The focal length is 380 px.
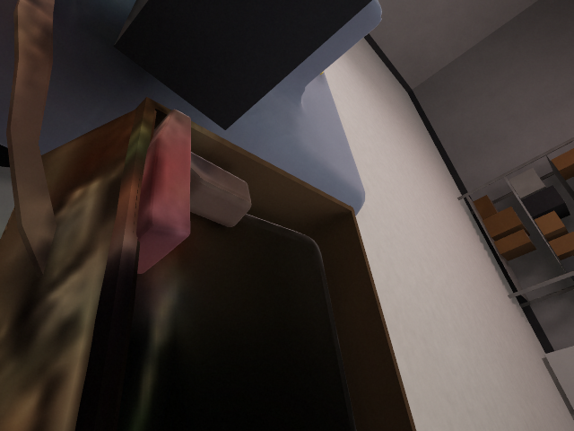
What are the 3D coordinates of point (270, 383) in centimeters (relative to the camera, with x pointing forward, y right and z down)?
(18.4, -0.8, 8.2)

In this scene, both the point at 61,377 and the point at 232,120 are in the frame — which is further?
the point at 232,120

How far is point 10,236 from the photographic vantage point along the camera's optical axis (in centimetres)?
16.6

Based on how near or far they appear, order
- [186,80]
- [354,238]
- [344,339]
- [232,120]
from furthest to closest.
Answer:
1. [232,120]
2. [186,80]
3. [354,238]
4. [344,339]

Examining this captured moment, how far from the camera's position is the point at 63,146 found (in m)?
0.193

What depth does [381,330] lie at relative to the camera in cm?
25.1

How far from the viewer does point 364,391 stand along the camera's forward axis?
243 mm

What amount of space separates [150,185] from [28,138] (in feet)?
0.168

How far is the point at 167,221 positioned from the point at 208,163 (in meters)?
0.074

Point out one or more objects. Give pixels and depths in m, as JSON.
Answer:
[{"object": "pinkish-red block", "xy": [164, 229], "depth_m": 0.134}]

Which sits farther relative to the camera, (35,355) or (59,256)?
(59,256)

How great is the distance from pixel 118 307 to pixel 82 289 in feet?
0.074

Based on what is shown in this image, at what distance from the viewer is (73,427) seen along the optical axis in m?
0.102

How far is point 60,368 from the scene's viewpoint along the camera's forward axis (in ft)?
0.379

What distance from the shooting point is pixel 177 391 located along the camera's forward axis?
146 mm

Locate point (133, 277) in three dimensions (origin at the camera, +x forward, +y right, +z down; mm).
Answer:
(127, -52, 21)

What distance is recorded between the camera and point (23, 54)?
15.6cm

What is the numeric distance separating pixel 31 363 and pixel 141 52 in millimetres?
330
